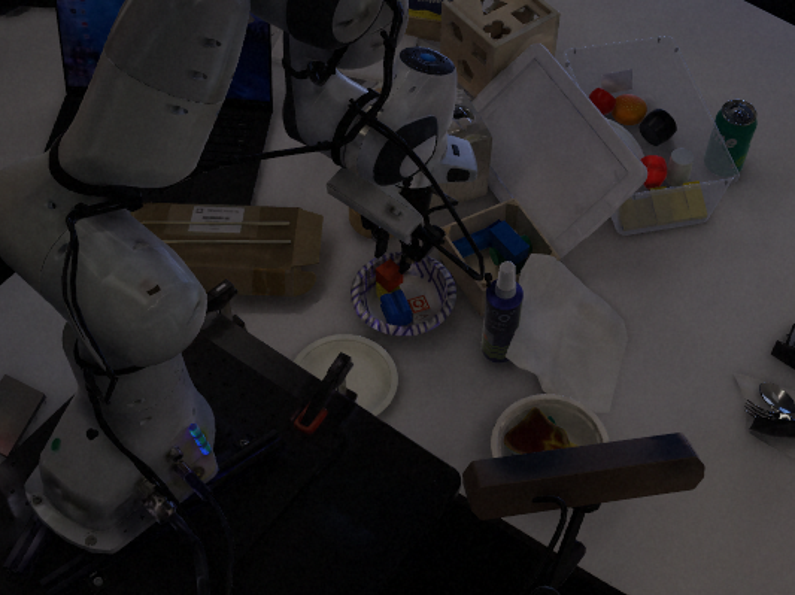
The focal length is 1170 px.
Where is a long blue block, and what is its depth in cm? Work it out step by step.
Position in the image: (513, 248)
Endpoints: (492, 226), (524, 259)
Apparent span = √((524 - 492)² + (259 - 226)²) = 46 px
Real span ≈ 6.8 cm
Distance = focal length · real span / apparent span = 1170 · 6.8 / 46 = 173.0 cm
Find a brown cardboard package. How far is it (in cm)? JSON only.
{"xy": [246, 264], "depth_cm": 169.7}
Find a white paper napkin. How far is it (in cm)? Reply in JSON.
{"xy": [591, 354], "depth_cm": 168.3}
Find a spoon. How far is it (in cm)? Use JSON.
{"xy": [780, 398], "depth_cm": 164.5}
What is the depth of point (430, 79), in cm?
139.7
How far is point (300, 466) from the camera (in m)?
1.392
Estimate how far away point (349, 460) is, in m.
1.413
